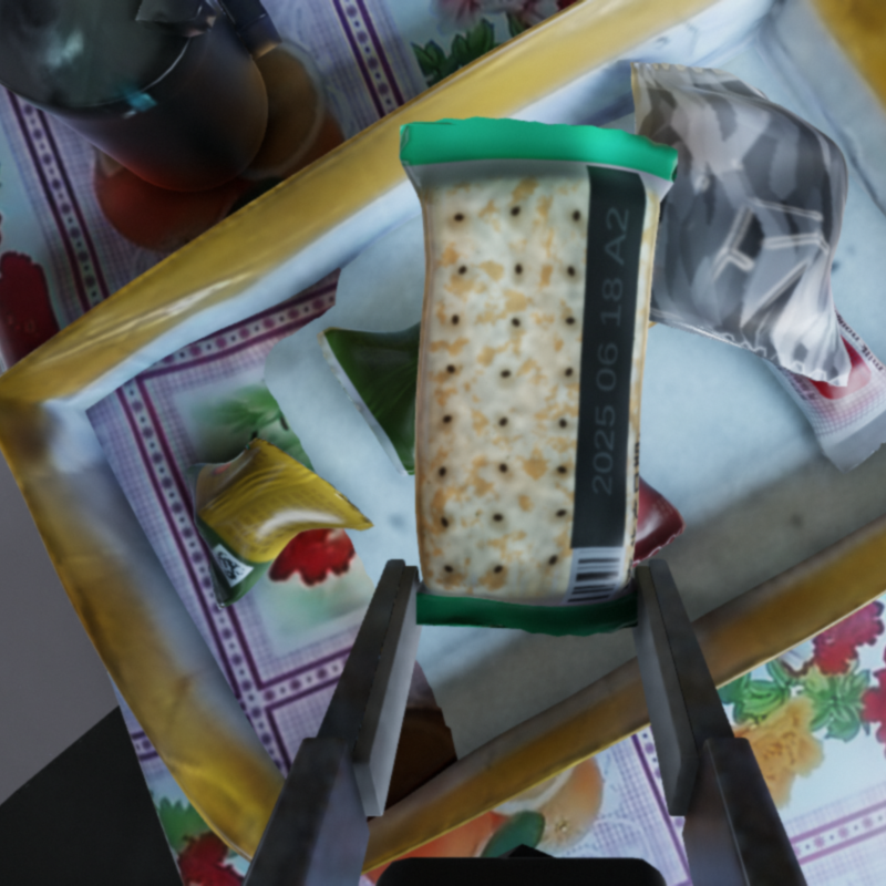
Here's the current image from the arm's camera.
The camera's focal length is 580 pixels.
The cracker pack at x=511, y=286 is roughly 48 mm across.
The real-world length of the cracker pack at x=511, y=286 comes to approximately 112 mm.
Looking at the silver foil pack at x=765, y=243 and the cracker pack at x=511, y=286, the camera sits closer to the cracker pack.
